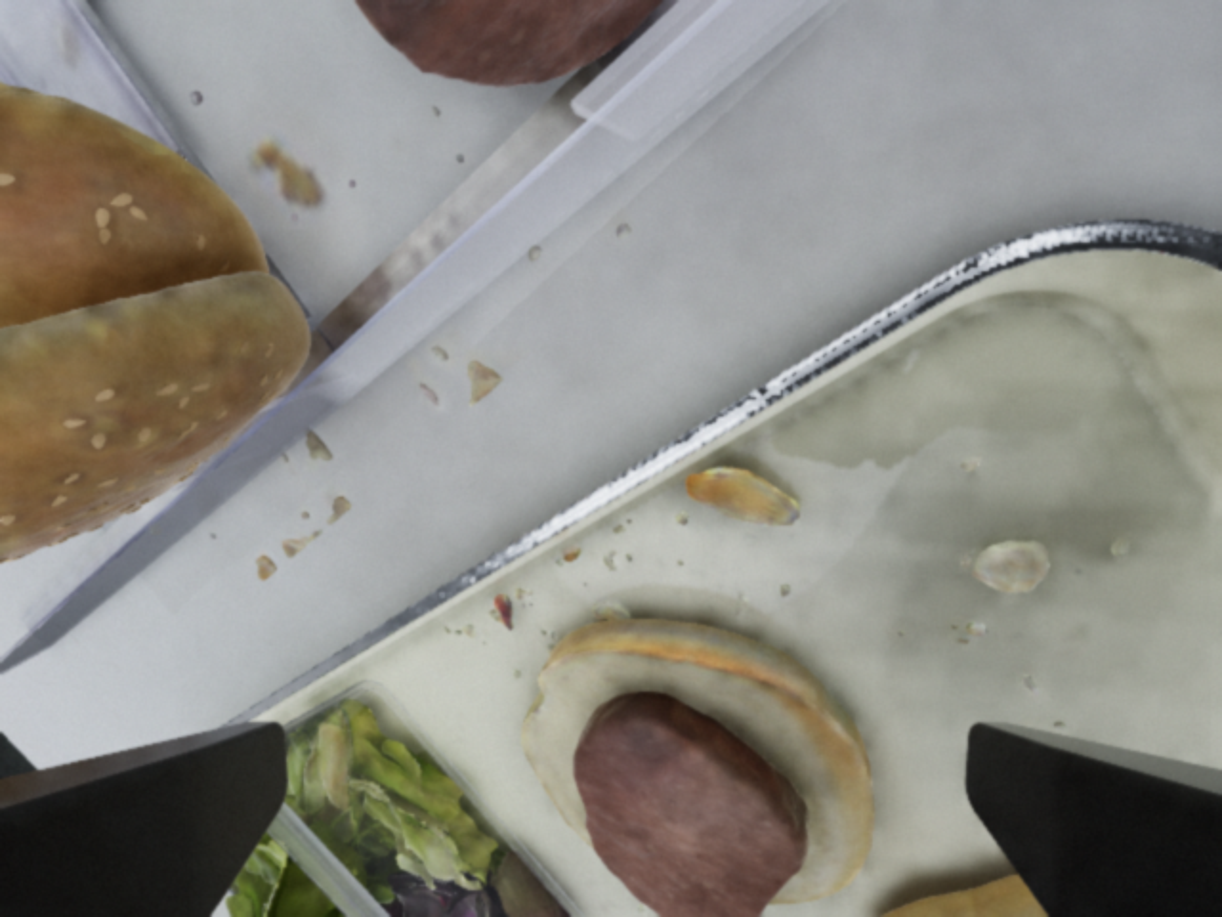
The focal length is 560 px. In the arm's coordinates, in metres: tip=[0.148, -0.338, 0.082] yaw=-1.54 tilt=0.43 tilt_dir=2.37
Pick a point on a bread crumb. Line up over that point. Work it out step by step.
Bread crumb: pixel (1014, 574)
Going straight down, the gripper lands at: (707, 513)
Error right in the picture ~ 0.061 m
Error up in the picture ~ -0.001 m
Picture right, in the arm's axes = (cos(yaw), sin(yaw)) = (cos(-1.54), sin(-1.54)) = (0.031, -1.000)
Picture up, in the arm's axes = (-sin(yaw), cos(yaw)) = (1.000, 0.031)
Move = error right * picture right + error up * picture up = 0.061 * (0.031, -1.000) + (-0.001) * (1.000, 0.031) = (0.001, -0.061) m
Goal = tip + move = (0.148, -0.338) + (0.001, -0.061) = (0.149, -0.399) m
Length of the move = sqrt(0.001**2 + (-0.061)**2) = 0.061 m
Already lined up (within 0.02 m)? 0.061 >= 0.02, so no
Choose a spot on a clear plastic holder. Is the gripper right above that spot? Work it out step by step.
Clear plastic holder: pixel (585, 151)
Going straight down, the gripper lands at: (707, 513)
Error right in the picture ~ -0.020 m
Error up in the picture ~ 0.073 m
Picture right, in the arm's axes = (cos(yaw), sin(yaw)) = (cos(-1.54), sin(-1.54)) = (0.031, -1.000)
Picture up, in the arm's axes = (-sin(yaw), cos(yaw)) = (1.000, 0.031)
Move = error right * picture right + error up * picture up = -0.020 * (0.031, -1.000) + 0.073 * (1.000, 0.031) = (0.072, 0.022) m
Goal = tip + move = (0.148, -0.338) + (0.072, 0.022) = (0.220, -0.316) m
Length of the move = sqrt(0.072**2 + 0.022**2) = 0.075 m
Lined up (within 0.02 m)? 0.075 >= 0.02, so no
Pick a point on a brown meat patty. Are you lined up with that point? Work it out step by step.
Brown meat patty: pixel (665, 812)
Going straight down, the gripper lands at: (707, 513)
Error right in the picture ~ -0.002 m
Error up in the picture ~ -0.069 m
Picture right, in the arm's axes = (cos(yaw), sin(yaw)) = (cos(-1.54), sin(-1.54)) = (0.031, -1.000)
Picture up, in the arm's axes = (-sin(yaw), cos(yaw)) = (1.000, 0.031)
Move = error right * picture right + error up * picture up = -0.002 * (0.031, -1.000) + (-0.069) * (1.000, 0.031) = (-0.069, 0.000) m
Goal = tip + move = (0.148, -0.338) + (-0.069, 0.000) = (0.079, -0.338) m
Length of the move = sqrt((-0.069)**2 + 0.000**2) = 0.069 m
Lined up (within 0.02 m)? 0.069 >= 0.02, so no
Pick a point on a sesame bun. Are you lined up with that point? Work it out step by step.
Sesame bun: pixel (77, 402)
Going straight down, the gripper lands at: (707, 513)
Error right in the picture ~ -0.084 m
Error up in the picture ~ 0.038 m
Picture right, in the arm's axes = (cos(yaw), sin(yaw)) = (cos(-1.54), sin(-1.54)) = (0.031, -1.000)
Picture up, in the arm's axes = (-sin(yaw), cos(yaw)) = (1.000, 0.031)
Move = error right * picture right + error up * picture up = -0.084 * (0.031, -1.000) + 0.038 * (1.000, 0.031) = (0.035, 0.085) m
Goal = tip + move = (0.148, -0.338) + (0.035, 0.085) = (0.183, -0.253) m
Length of the move = sqrt(0.035**2 + 0.085**2) = 0.092 m
Lined up (within 0.02 m)? 0.092 >= 0.02, so no
